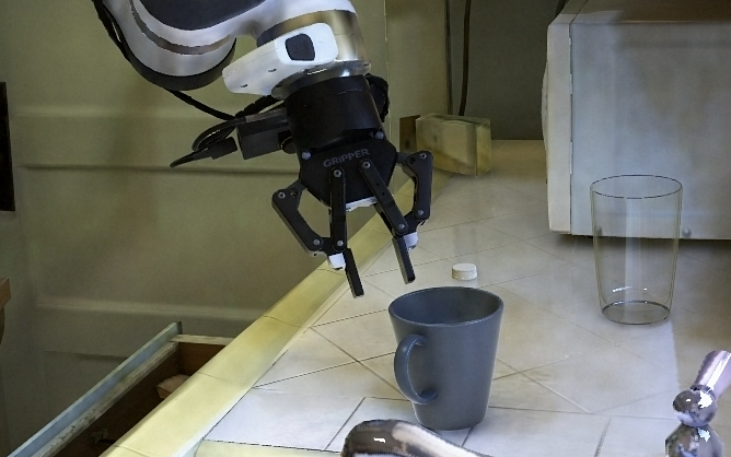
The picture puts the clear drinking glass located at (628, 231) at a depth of 1.27 meters.
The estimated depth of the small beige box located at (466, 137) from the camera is 1.87 meters.
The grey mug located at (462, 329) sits 1.06 meters from the camera.
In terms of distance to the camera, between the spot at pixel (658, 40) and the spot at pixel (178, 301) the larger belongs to the spot at pixel (178, 301).
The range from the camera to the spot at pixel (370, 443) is 0.63 meters.
